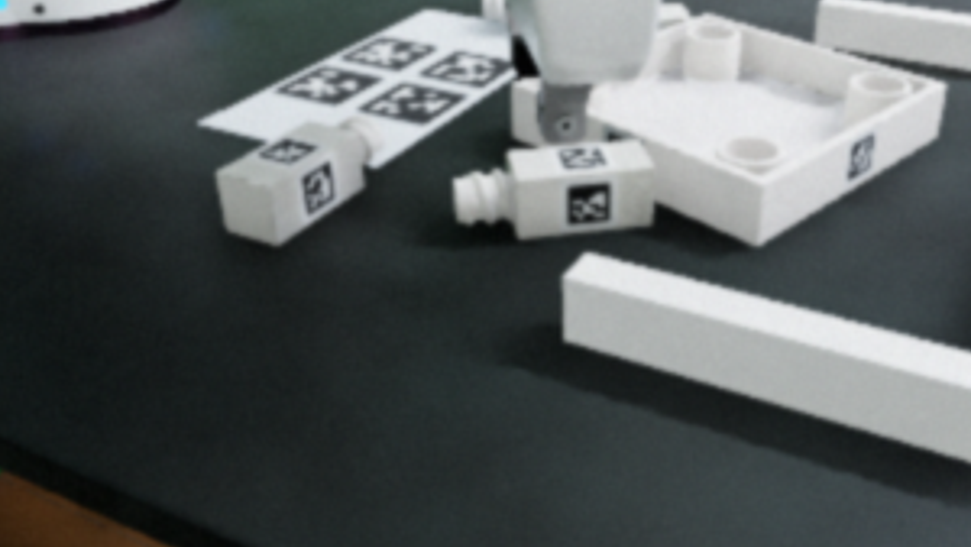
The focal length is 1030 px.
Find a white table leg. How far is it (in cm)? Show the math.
Pixel: (619, 169)
Edge pixels: (453, 200), (653, 182)
Size in pixels = √((653 - 453)² + (200 - 182)²) = 201 px
True size ≈ 8.9 cm
Depth = focal length × true size / size in pixels = 1030 × 8.9 / 201 = 45.6 cm
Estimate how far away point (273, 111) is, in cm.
58.1
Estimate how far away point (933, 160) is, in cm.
53.6
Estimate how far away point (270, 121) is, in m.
0.57
